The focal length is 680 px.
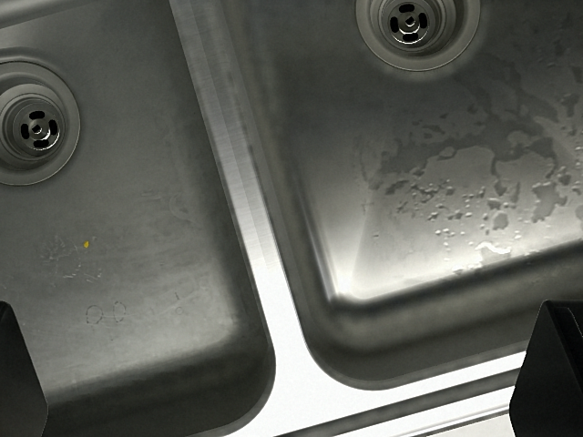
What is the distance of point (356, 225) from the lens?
2.019 feet

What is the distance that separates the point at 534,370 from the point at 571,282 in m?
0.561

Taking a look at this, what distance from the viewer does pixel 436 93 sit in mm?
615

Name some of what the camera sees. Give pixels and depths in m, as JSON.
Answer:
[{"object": "drain strainer", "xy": [413, 26], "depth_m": 0.661}]

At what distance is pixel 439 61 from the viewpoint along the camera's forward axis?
24.32 inches

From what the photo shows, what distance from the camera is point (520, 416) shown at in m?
0.084

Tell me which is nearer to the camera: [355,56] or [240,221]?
[240,221]

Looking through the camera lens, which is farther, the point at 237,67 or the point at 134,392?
the point at 134,392

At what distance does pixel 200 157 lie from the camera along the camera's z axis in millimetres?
608

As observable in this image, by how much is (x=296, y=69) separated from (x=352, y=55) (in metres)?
0.052

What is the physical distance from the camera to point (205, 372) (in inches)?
24.04

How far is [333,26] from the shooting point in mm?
614

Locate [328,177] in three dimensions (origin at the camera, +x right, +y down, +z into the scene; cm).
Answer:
(3.3, -3.7, 61.4)

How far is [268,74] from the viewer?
60.7cm

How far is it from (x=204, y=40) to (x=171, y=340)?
276mm

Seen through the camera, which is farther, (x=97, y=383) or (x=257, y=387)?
(x=97, y=383)

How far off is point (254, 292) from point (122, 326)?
0.182m

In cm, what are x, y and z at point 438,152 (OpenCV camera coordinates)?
(13.3, -6.0, 61.5)
